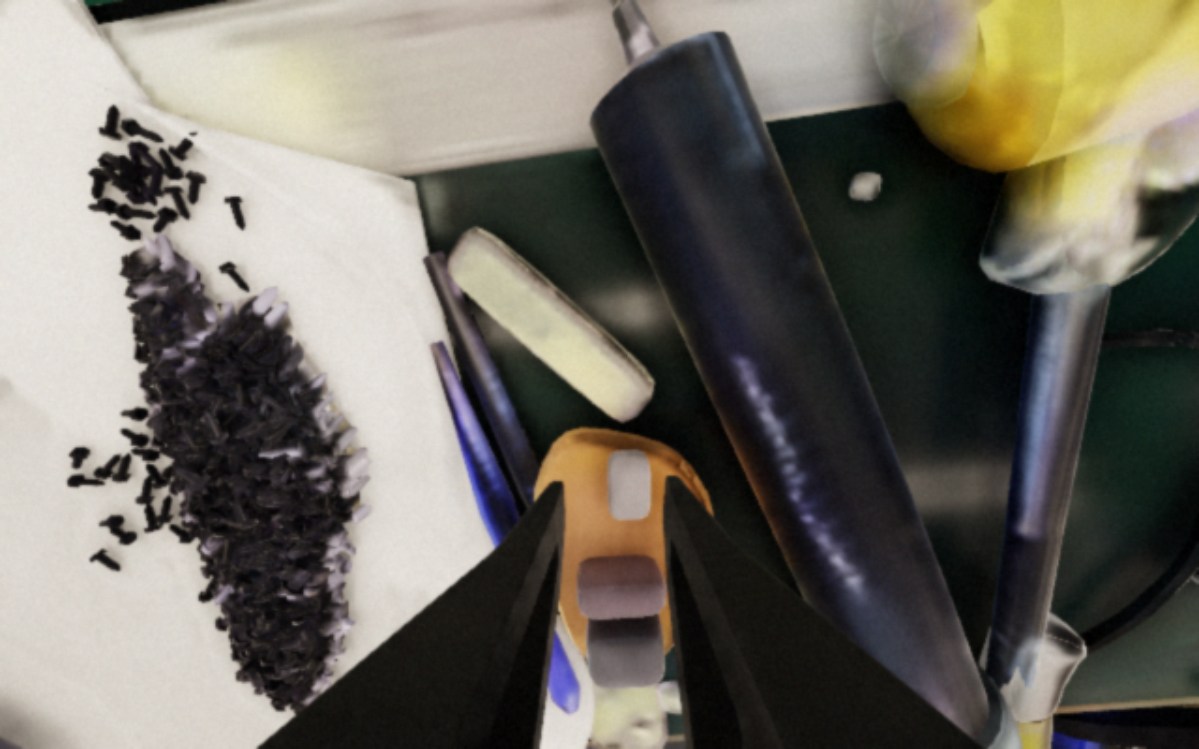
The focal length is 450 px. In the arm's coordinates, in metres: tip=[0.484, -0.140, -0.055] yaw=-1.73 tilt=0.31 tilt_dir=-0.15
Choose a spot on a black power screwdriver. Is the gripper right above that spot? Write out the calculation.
Black power screwdriver: at (737, 321)
Where the gripper would land: (614, 469)
Error right in the image ~ 0.027 m
Error up in the image ~ 0.044 m
Image right, in the arm's axes = (cos(yaw), sin(yaw)) = (cos(-1.73), sin(-1.73)) = (-0.159, -0.987)
Image up, in the arm's axes = (-sin(yaw), cos(yaw)) = (0.987, -0.159)
Move = error right * image right + error up * image up = 0.027 * (-0.159, -0.987) + 0.044 * (0.987, -0.159) = (0.039, -0.034) m
Target = tip + move = (0.484, -0.140) + (0.039, -0.034) = (0.523, -0.174) m
Distance to move = sqrt(0.039**2 + (-0.034)**2) = 0.052 m
Lined up (within 0.02 m)? 0.052 >= 0.02, so no
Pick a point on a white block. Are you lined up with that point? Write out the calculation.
White block: at (624, 392)
Where the gripper would land: (614, 469)
Error right in the image ~ 0.003 m
Error up in the image ~ 0.021 m
Image right, in the arm's axes = (cos(yaw), sin(yaw)) = (cos(-1.73), sin(-1.73)) = (-0.159, -0.987)
Image up, in the arm's axes = (-sin(yaw), cos(yaw)) = (0.987, -0.159)
Move = error right * image right + error up * image up = 0.003 * (-0.159, -0.987) + 0.021 * (0.987, -0.159) = (0.020, -0.006) m
Target = tip + move = (0.484, -0.140) + (0.020, -0.006) = (0.504, -0.146) m
Distance to move = sqrt(0.020**2 + (-0.006)**2) = 0.021 m
Lined up (within 0.02 m)? 0.021 >= 0.02, so no
